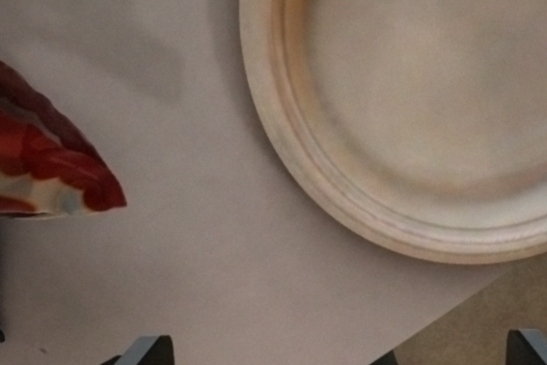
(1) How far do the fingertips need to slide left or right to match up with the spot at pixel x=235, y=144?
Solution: Roughly 0.049 meters left for the spot at pixel x=235, y=144.
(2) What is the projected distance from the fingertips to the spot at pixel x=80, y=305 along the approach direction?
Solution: Estimated 0.133 meters.
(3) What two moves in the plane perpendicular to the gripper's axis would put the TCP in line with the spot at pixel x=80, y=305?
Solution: The alignment correction needed for the spot at pixel x=80, y=305 in the tool frame is 0.132 meters left and 0.032 meters down.
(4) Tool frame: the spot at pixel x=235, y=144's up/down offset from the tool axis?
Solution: Just 0.048 meters up.
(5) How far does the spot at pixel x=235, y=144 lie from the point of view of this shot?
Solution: Its depth is about 0.266 meters.
